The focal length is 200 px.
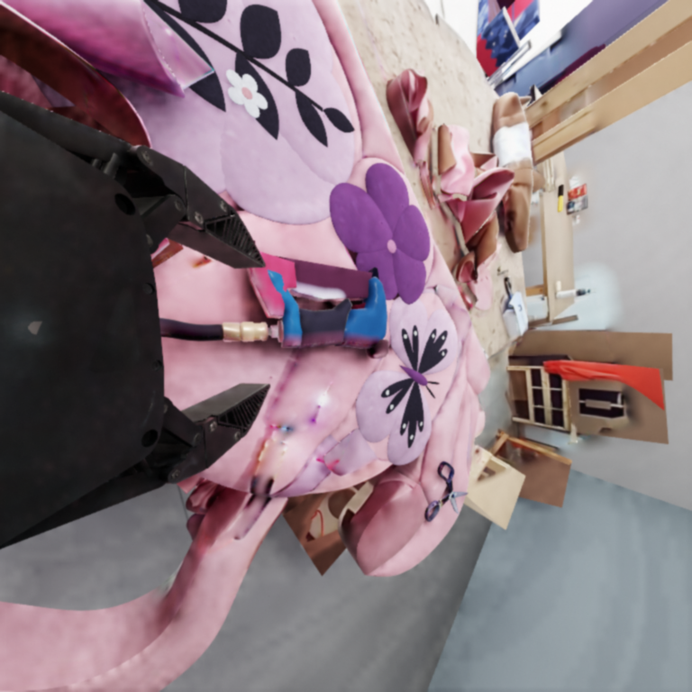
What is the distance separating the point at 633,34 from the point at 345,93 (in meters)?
1.222

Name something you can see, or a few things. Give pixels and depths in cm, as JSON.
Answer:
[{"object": "white box", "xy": [521, 322], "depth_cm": 96.6}, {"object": "blue pneumatic stapler", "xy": [338, 330], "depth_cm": 27.4}, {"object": "dark handled scissors", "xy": [441, 503], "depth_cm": 50.1}]

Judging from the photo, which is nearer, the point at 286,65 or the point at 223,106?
the point at 223,106

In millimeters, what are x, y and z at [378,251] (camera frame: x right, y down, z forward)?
(60, -172, 368)

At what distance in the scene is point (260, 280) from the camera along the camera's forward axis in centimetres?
22.8

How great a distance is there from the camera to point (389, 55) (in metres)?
0.514

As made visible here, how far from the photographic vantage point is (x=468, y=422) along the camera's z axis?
582mm

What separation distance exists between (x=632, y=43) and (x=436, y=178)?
0.869m

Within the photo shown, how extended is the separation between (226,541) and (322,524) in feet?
4.519

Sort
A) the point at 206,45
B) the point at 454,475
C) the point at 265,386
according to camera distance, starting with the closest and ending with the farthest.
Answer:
1. the point at 265,386
2. the point at 206,45
3. the point at 454,475

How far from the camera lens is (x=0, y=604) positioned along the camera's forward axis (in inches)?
8.16

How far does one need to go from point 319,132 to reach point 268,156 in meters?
0.101

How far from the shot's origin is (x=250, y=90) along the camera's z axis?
24.7 centimetres

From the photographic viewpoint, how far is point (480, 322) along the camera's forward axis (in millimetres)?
818

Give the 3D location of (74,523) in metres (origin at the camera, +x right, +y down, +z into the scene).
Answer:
(-1.140, 0.747, 0.848)

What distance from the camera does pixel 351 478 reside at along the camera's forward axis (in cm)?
36.4

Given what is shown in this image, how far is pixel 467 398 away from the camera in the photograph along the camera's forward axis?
0.582 m

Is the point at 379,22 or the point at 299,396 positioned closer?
the point at 299,396
